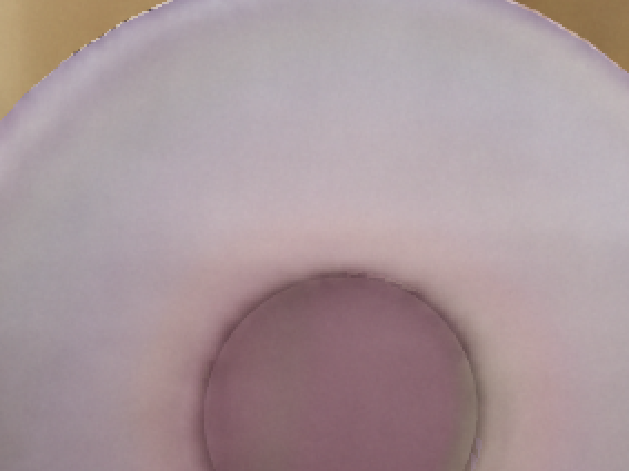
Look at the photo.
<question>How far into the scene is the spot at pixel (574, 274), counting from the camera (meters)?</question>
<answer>Around 0.06 m.</answer>
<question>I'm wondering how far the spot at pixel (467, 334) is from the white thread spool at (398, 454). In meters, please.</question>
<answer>Around 0.01 m.</answer>
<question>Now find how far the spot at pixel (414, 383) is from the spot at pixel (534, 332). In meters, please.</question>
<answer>Around 0.01 m.</answer>
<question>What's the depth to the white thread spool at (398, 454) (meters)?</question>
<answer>Around 0.06 m.</answer>
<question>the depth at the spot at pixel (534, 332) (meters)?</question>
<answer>Around 0.06 m.</answer>
